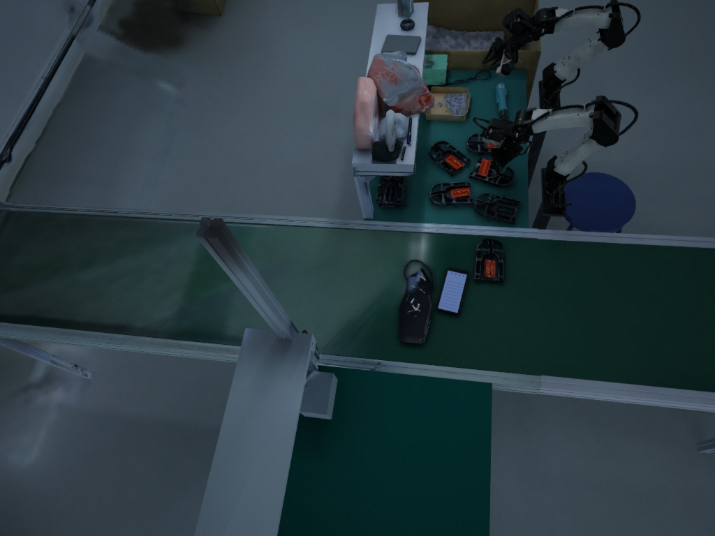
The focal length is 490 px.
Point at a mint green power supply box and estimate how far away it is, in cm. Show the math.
Pixel: (436, 70)
Opposite edges: (436, 54), (436, 84)
Size in the image = 84 - 54 = 30 px
Physical size: about 12.4 cm
Distance from the camera = focal length * physical size / size in the image = 490 * 12.4 / 30 = 202.5 cm
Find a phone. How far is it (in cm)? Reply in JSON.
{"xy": [454, 297], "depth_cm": 169.8}
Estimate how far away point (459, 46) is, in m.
2.38
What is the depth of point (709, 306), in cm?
158.5
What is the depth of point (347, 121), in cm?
327.1
